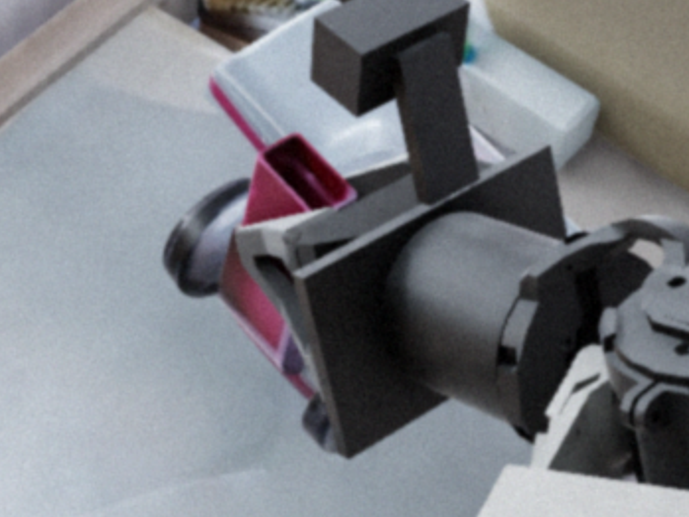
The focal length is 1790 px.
The distance from the camera to the spot at pixel (579, 482) is 44.7cm.
The distance from the camera to the spot at pixel (180, 145) is 85.5cm.
The distance from the camera to the spot at pixel (18, 127) is 85.9cm.
The distance from the camera to the spot at pixel (587, 289) is 52.0cm.
